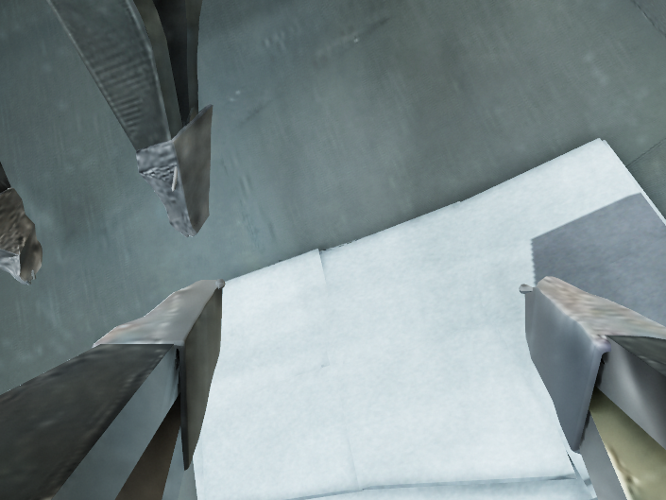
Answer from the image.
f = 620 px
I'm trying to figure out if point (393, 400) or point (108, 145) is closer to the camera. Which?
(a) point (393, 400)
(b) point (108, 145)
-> a
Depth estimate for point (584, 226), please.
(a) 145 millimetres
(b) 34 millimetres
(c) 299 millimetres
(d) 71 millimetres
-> c
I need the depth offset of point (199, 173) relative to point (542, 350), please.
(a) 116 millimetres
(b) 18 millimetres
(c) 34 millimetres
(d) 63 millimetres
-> d
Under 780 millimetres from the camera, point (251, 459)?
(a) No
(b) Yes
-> b
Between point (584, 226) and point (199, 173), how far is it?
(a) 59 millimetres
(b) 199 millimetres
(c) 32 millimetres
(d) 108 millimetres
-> b
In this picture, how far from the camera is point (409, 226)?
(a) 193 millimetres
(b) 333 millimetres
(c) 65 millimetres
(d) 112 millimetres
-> b
